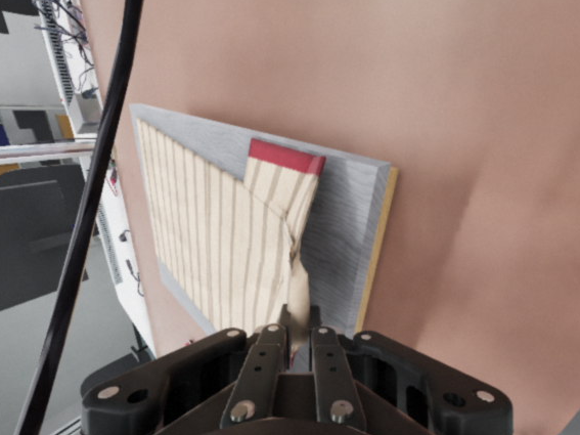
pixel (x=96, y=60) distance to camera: 79 cm.
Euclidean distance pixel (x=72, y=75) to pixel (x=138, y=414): 145 cm.
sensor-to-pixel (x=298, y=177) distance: 20 cm.
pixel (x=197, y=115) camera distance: 47 cm.
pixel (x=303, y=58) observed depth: 28 cm.
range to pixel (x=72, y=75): 108 cm.
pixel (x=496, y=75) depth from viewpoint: 17 cm.
